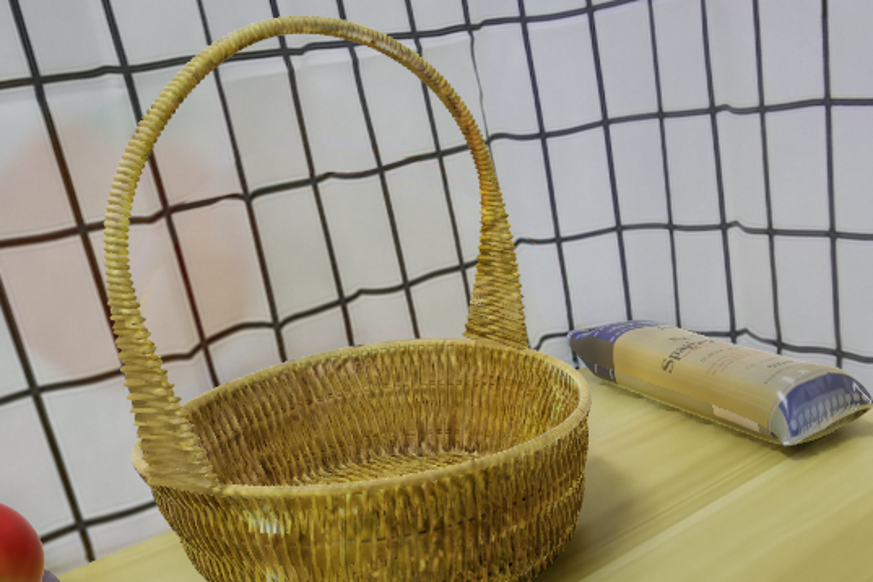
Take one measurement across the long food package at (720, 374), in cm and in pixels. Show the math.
Physical size ~ 5.9 cm
Edges: (709, 419), (729, 343)
Apparent size = sqrt((729 - 709)**2 + (419 - 343)**2) = 79 px
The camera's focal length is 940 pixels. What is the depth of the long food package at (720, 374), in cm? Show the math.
Distance = focal length * physical size / apparent size = 940 * 5.9 / 79 = 70.2 cm
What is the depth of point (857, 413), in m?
0.621
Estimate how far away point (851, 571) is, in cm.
46.9
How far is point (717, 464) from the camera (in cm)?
61.0
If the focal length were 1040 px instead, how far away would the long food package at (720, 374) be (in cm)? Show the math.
Distance = focal length * physical size / apparent size = 1040 * 5.9 / 79 = 77.7 cm
